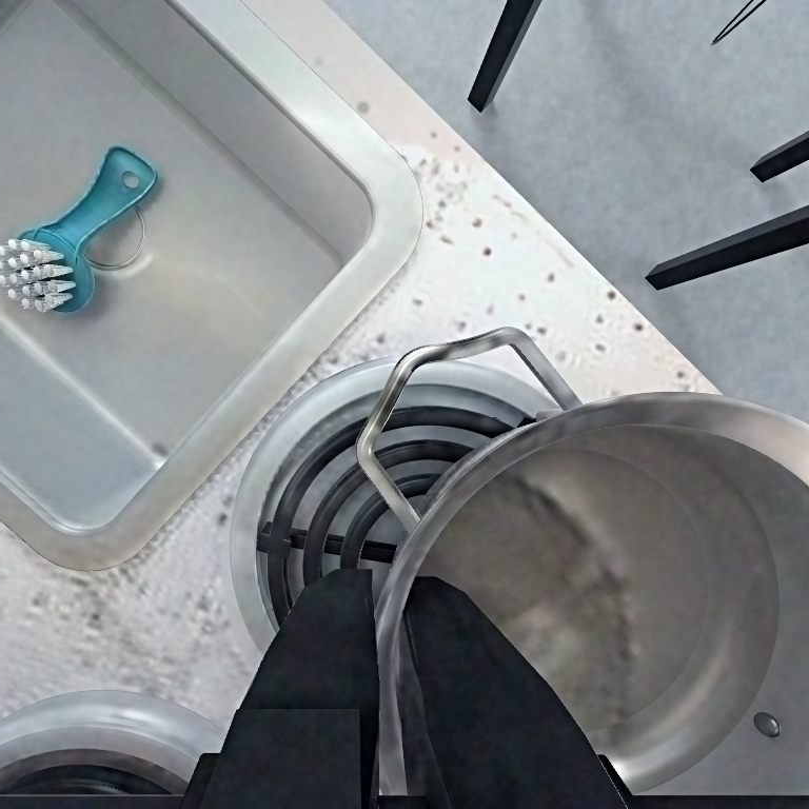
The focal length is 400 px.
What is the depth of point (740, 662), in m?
0.093
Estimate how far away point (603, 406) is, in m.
0.063
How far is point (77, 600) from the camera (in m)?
0.143
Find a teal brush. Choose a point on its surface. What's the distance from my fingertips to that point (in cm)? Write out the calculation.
Where the fingertips would meet: at (382, 628), depth ~ 8.2 cm
Teal brush: at (43, 271), depth ~ 17.7 cm
Forward = object depth - fingertip depth = 17.7 - 8.2 = 9.5 cm
Right of the fingertips ~ -14.3 cm
Down from the fingertips ~ -10.5 cm
Distance = sqrt(forward**2 + right**2 + down**2) = sqrt(9.5**2 + (-14.3)**2 + (-10.5)**2) = 20.1 cm
